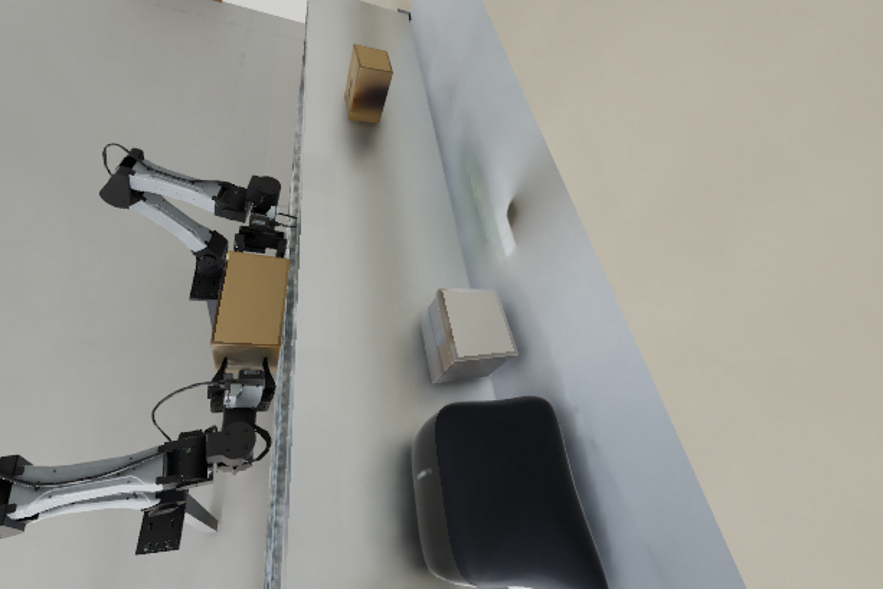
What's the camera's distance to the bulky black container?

49.2cm

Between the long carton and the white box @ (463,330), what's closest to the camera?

the white box

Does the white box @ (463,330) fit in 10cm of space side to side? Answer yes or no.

no

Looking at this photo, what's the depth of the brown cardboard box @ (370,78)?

101.1cm

